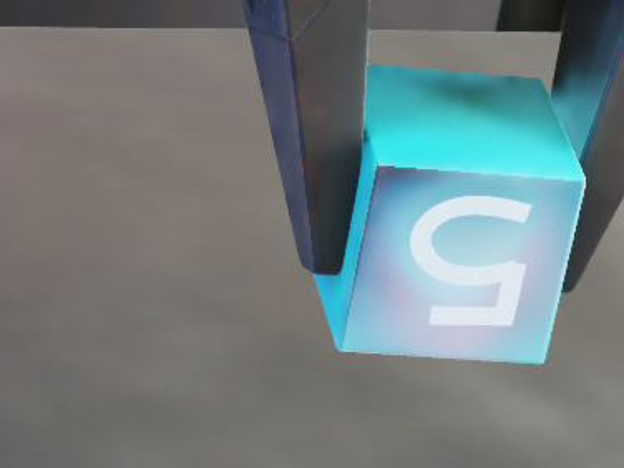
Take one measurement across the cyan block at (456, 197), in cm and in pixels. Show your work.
Real span ≈ 4.2 cm
Edge pixels: (420, 356), (485, 75)
Span in pixels = √((485 - 420)² + (356 - 75)²) = 288 px
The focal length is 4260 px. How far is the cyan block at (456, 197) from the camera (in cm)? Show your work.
Depth = focal length × real span / span in pixels = 4260 × 4.2 / 288 = 62.1 cm
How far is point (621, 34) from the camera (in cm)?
57.9
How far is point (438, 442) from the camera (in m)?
0.668
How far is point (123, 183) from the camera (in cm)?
73.5
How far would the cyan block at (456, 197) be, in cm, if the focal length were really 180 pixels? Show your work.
Depth = focal length × real span / span in pixels = 180 × 4.2 / 288 = 2.6 cm
